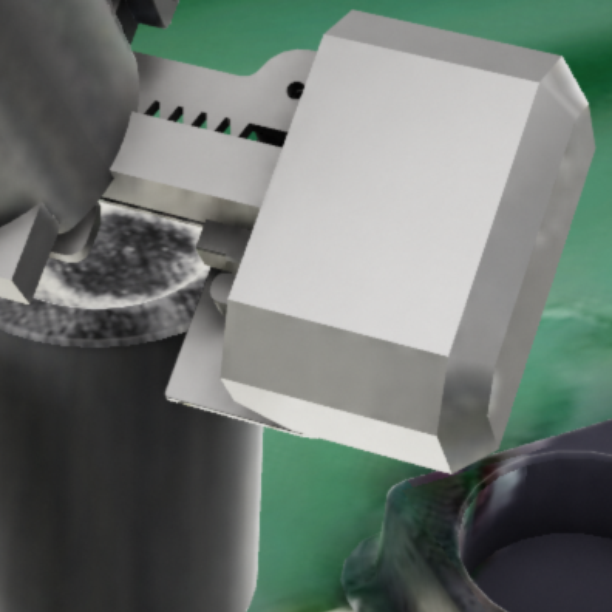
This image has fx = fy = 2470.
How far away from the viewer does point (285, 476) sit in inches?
about 26.8 in
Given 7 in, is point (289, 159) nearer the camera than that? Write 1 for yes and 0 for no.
0
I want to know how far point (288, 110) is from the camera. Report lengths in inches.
about 14.8 in
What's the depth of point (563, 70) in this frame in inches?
about 14.4 in
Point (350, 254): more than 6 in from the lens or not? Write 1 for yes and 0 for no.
1
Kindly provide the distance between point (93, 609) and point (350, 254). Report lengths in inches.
about 5.5 in
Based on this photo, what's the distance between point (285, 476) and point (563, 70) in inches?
about 13.0 in
